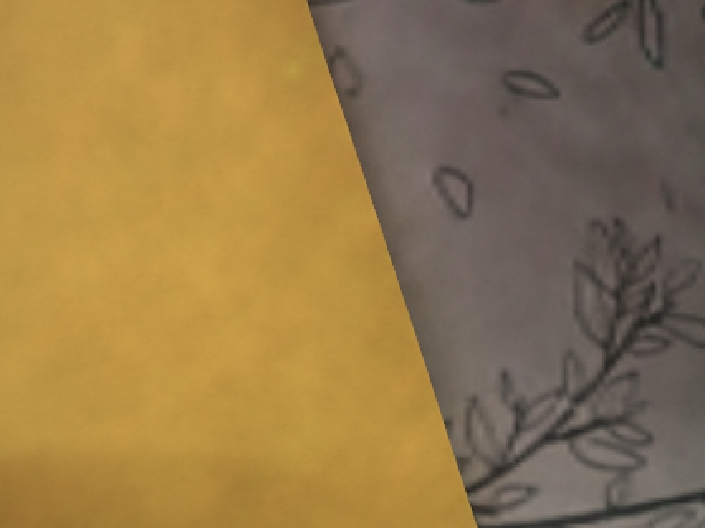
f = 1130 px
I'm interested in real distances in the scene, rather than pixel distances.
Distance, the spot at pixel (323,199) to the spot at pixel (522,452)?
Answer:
3.0 cm.
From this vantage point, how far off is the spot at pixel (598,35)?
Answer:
11.3 cm.
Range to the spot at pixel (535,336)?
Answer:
10.6 cm.
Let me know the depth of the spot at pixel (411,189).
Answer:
10.8 cm.
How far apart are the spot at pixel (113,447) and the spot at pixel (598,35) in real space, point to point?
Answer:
6.1 cm.
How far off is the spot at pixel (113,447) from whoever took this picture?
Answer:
9.8 cm.
